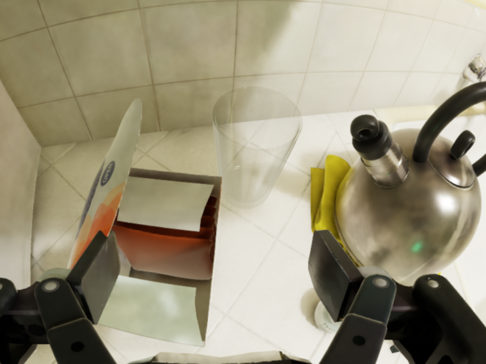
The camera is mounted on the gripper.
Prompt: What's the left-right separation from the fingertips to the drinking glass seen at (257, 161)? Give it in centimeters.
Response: right 4.0 cm

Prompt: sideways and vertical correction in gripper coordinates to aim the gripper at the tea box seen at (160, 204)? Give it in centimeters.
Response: left 4.1 cm, down 2.3 cm

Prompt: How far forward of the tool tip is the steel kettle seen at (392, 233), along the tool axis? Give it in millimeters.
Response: 87 mm

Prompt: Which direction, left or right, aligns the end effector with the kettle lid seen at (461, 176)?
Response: right

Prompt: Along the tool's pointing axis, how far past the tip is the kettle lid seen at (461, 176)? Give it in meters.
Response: 0.074 m

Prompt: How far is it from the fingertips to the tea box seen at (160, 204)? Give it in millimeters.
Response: 101 mm

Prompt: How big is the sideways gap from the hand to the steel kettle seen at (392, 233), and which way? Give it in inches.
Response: right 6.9 in

